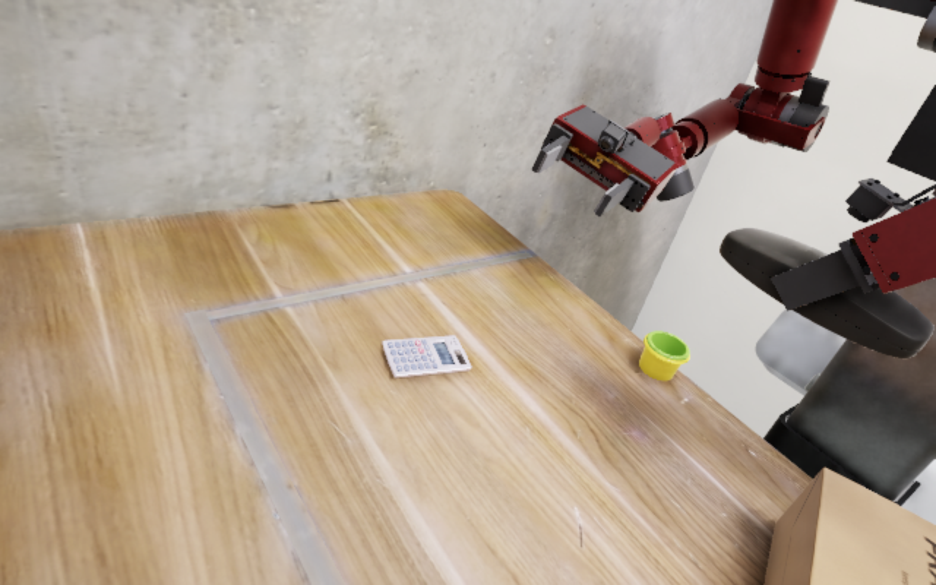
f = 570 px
measured depth of the white pocket calculator at (426, 361) ... 599 mm
the white pocket calculator at (426, 361) len ... 87 mm
measured distance the small yellow green container at (654, 367) to the small green yellow cup at (666, 348) ... 42 mm
the small green yellow cup at (666, 348) depth from viewpoint ... 690 mm
